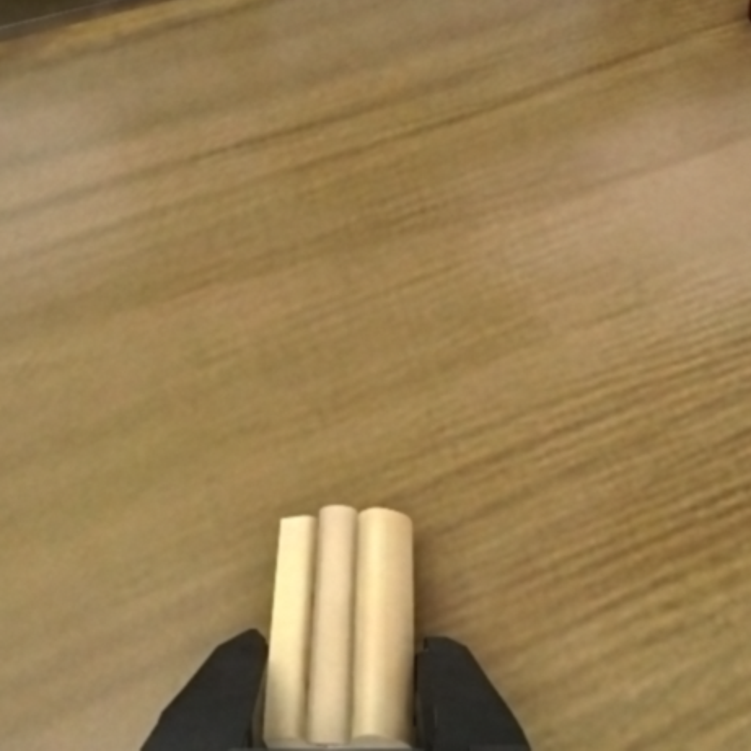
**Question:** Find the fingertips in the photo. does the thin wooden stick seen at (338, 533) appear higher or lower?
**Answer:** higher

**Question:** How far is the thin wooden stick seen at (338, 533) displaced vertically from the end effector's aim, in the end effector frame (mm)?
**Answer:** up: 31

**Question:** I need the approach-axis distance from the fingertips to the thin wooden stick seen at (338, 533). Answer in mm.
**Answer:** 7

